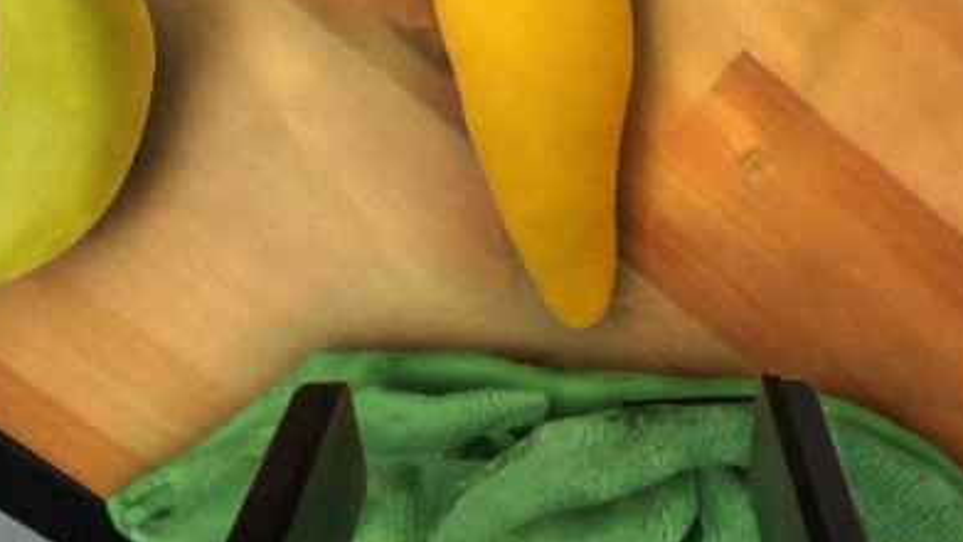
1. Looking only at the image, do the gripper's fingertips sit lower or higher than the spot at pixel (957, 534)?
Higher.
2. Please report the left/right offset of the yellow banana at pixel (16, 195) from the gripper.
11.6 centimetres to the left.
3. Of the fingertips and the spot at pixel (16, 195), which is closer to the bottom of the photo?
The fingertips.
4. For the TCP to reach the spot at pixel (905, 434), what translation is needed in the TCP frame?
8.3 centimetres to the right, 6.7 centimetres down, 6.2 centimetres forward.
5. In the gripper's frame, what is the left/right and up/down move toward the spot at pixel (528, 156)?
0.9 centimetres to the left, 1.2 centimetres up.
